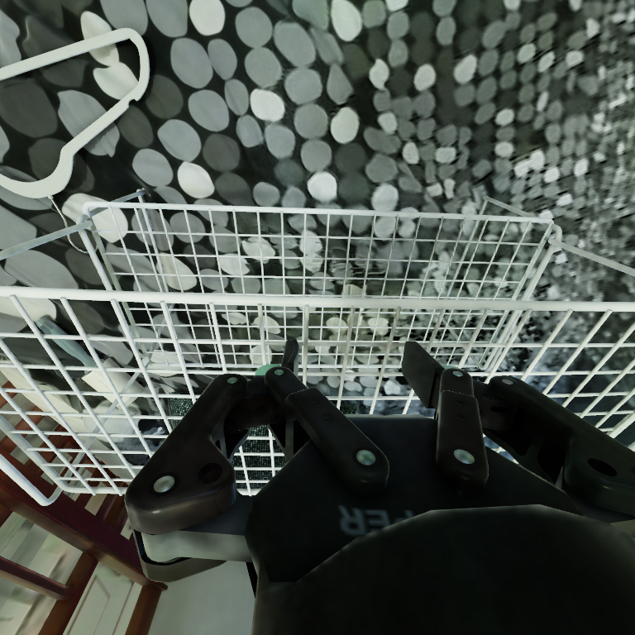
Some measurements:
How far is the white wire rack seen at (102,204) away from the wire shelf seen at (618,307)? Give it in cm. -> 45.9 cm
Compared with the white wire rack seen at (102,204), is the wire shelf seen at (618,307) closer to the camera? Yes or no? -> yes
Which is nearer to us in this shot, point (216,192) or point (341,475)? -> point (341,475)
